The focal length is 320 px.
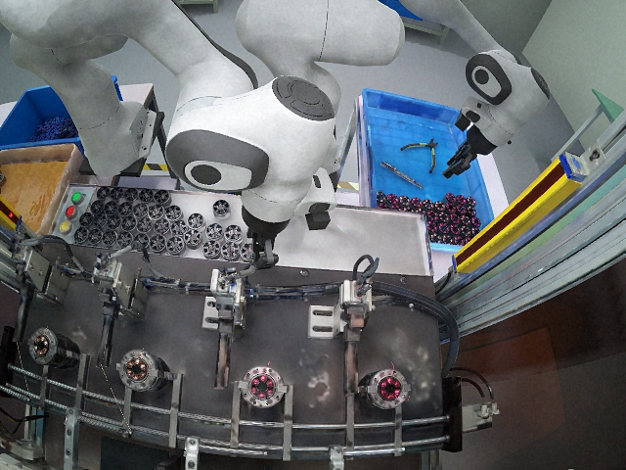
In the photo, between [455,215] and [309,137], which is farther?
[455,215]

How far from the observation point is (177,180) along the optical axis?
1.486 meters

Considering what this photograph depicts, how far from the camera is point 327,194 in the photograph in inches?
17.31

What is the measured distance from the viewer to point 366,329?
0.553 metres

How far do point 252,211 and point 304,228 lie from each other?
245 millimetres

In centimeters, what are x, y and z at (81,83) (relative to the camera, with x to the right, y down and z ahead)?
(-42.3, -27.6, 44.3)

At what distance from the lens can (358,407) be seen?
0.487m

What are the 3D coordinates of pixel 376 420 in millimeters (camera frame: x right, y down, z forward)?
(106, 312, 479)

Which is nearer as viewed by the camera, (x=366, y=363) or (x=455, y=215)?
(x=366, y=363)

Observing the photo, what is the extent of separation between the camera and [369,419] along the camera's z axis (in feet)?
1.571

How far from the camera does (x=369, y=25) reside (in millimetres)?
378

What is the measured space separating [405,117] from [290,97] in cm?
87.7

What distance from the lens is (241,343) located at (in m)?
0.513

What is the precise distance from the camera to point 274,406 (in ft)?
1.547

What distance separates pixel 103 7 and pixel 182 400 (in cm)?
52.9

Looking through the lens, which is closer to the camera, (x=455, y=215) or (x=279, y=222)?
(x=279, y=222)

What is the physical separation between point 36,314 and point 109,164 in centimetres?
35.7
